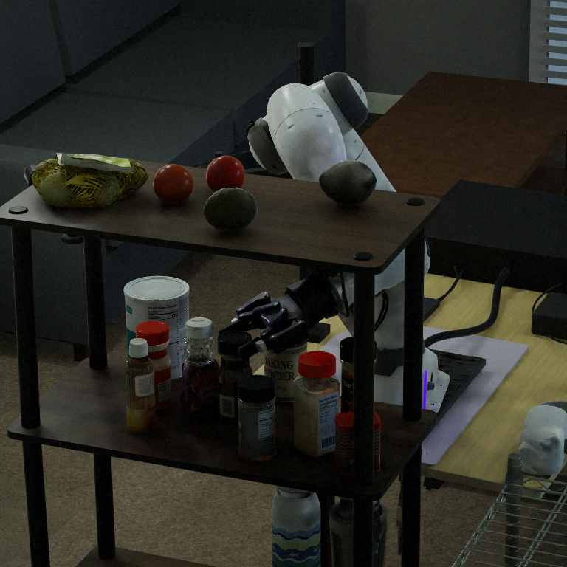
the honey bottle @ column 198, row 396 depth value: 3.3 metres
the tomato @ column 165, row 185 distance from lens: 3.1 metres
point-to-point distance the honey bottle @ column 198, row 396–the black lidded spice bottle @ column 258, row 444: 0.2 metres
